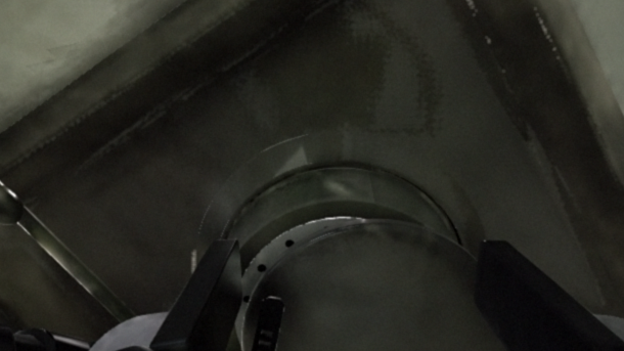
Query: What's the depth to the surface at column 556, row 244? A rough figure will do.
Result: ~13 centimeters
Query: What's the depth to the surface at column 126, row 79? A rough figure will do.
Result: ~9 centimeters
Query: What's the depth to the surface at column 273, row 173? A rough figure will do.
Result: ~11 centimeters
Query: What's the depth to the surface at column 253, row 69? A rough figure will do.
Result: ~11 centimeters
